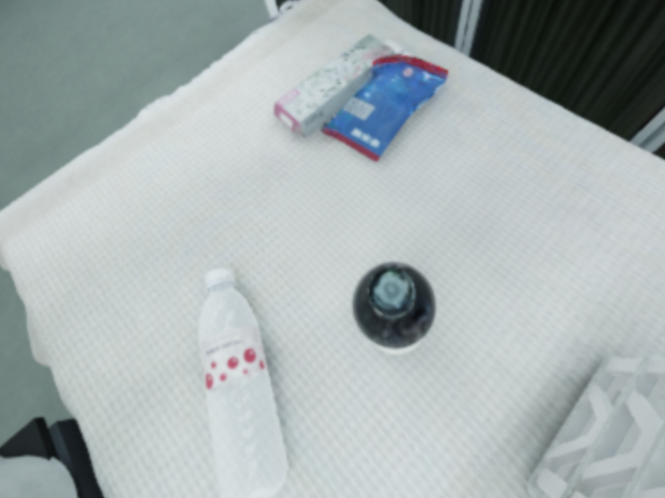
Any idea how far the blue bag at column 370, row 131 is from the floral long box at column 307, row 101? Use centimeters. The distance of the blue bag at column 370, row 131 from the floral long box at column 307, row 101 is about 10.4 cm.
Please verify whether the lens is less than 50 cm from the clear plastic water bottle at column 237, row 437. yes
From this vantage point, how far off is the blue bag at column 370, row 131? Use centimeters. The distance from the camera to the blue bag at column 370, row 131 is 45.4 cm.
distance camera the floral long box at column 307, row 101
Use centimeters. Seen from the camera, the floral long box at column 307, row 101 lies at a depth of 46.7 cm.
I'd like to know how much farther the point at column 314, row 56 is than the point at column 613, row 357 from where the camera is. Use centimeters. The additional distance from the camera to the point at column 314, row 56, beyond the point at column 613, row 357, is 20.7 cm.
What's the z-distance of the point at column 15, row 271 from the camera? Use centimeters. The camera is separated from the point at column 15, row 271 by 52.2 cm.
